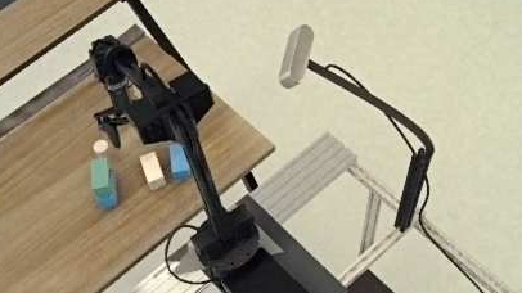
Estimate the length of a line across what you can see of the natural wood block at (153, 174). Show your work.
Physical size ≈ 6.6 cm
Edge pixels: (147, 154), (158, 187)
Size in the image = √((158 − 147)² + (187 − 154)²) = 35 px
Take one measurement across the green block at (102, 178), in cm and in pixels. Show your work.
Physical size ≈ 6.9 cm
Edge pixels: (102, 158), (102, 196)
Size in the image = 196 − 158 = 38 px
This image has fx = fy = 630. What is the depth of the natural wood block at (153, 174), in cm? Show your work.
Depth = focal length × physical size / size in the image = 630 × 6.6 / 35 = 118.8 cm
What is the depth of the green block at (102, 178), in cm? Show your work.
Depth = focal length × physical size / size in the image = 630 × 6.9 / 38 = 114.4 cm
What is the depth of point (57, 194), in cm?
116.9
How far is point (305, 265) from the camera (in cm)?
104.4
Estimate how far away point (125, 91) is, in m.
1.020
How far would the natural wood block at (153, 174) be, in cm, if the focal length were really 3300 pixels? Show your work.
Depth = focal length × physical size / size in the image = 3300 × 6.6 / 35 = 622.3 cm
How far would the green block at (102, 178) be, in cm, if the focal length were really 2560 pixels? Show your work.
Depth = focal length × physical size / size in the image = 2560 × 6.9 / 38 = 464.8 cm
